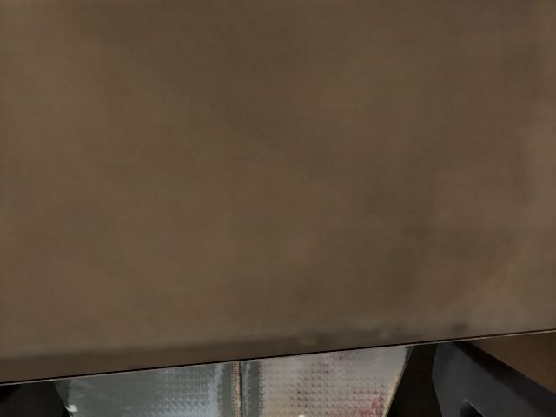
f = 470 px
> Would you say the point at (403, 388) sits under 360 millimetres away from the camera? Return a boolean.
True
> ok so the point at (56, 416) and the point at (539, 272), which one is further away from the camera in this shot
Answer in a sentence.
The point at (56, 416) is further.
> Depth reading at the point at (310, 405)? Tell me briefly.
Roughly 105 millimetres.
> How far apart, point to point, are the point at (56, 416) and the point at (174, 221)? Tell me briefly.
Close to 83 millimetres.
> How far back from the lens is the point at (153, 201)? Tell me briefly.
Somewhere near 48 millimetres.
